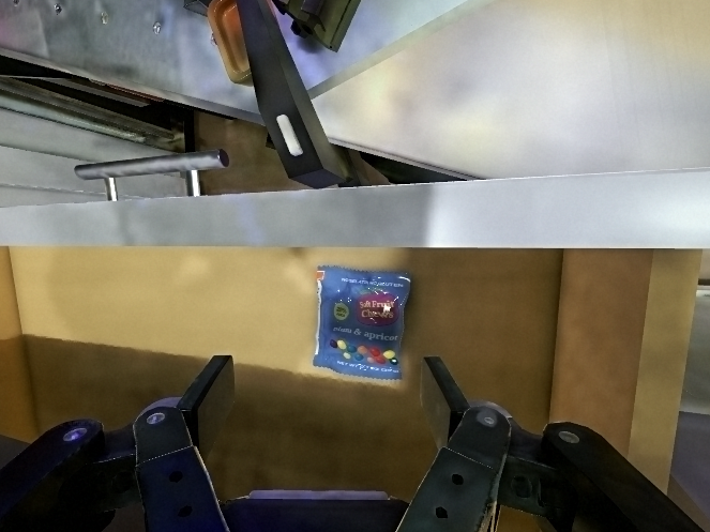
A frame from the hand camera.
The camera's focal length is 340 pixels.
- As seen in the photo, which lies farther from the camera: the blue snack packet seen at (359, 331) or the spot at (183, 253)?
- the spot at (183, 253)
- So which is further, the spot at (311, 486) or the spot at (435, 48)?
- the spot at (311, 486)
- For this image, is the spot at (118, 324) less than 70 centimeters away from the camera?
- yes
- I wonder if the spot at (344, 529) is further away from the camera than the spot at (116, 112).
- no
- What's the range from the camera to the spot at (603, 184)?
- roughly 9.1 centimeters
